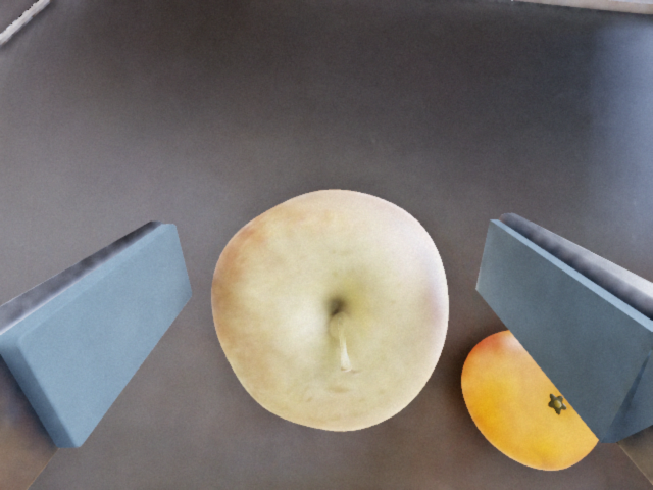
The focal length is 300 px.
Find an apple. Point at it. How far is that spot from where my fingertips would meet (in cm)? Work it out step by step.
Where the fingertips would meet: pixel (331, 258), depth ≈ 8.0 cm
Apple: pixel (361, 336), depth ≈ 8.0 cm
Forward = object depth - fingertip depth = 8.0 - 8.0 = 0.0 cm
Right of the fingertips ≈ 0.8 cm
Down from the fingertips ≈ 2.1 cm
Total distance = sqrt(forward^2 + right^2 + down^2) = sqrt(0.0^2 + 0.8^2 + 2.1^2) = 2.2 cm
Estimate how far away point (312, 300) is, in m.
0.083
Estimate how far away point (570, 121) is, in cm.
15.2
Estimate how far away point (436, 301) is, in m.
0.081
